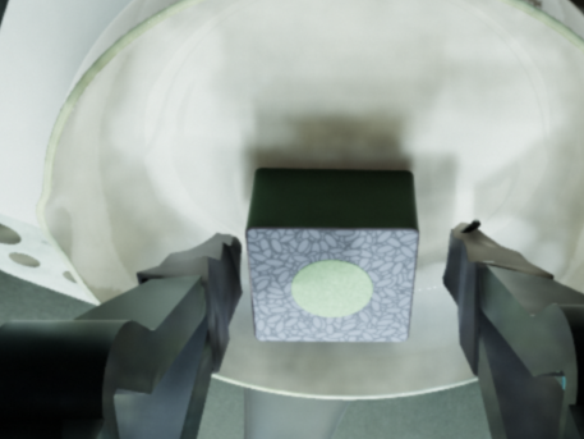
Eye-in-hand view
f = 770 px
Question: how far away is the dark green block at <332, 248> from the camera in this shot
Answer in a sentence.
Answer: I'd say 16.6 centimeters.

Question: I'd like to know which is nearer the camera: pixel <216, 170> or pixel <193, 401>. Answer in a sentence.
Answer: Pixel <193, 401> sits closer.

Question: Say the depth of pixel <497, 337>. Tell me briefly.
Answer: Looks like 15.3 centimeters.

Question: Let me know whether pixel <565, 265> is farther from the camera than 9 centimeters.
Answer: yes

